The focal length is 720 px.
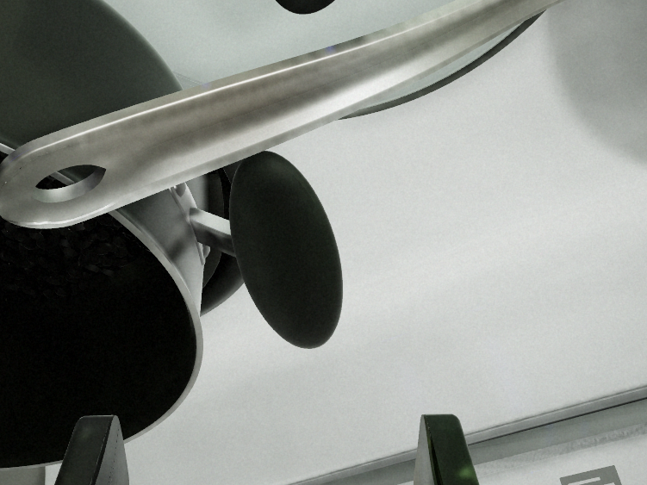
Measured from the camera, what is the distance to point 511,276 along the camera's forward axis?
416mm

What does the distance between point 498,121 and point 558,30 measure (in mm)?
52

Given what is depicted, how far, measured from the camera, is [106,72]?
0.236 m

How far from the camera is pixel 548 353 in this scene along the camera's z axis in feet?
1.287

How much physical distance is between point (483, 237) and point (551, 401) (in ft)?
0.314

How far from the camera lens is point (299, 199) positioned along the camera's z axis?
0.216 metres

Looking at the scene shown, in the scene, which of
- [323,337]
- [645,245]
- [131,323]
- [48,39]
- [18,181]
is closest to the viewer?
[18,181]

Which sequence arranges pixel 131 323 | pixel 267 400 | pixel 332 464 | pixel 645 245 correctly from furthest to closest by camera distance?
pixel 267 400 > pixel 332 464 > pixel 645 245 > pixel 131 323

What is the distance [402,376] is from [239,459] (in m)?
0.120

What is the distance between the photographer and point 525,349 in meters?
0.399

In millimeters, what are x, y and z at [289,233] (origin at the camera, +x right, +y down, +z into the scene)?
(-11, -3, 223)

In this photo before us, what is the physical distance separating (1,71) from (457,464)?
0.165 metres

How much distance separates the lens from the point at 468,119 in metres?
0.350

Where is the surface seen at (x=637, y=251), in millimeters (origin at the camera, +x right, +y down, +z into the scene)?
(169, 5, 394)

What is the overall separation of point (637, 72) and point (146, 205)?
0.780 ft

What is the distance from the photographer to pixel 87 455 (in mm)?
120

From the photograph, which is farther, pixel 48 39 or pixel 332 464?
pixel 332 464

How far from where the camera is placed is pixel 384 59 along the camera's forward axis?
0.658 feet

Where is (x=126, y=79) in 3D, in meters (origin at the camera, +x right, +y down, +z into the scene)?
(-0.068, -0.056, 0.243)

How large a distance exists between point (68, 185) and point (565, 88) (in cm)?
23.9

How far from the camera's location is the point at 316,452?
0.430 m

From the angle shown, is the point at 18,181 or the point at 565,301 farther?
the point at 565,301

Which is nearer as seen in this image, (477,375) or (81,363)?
(81,363)
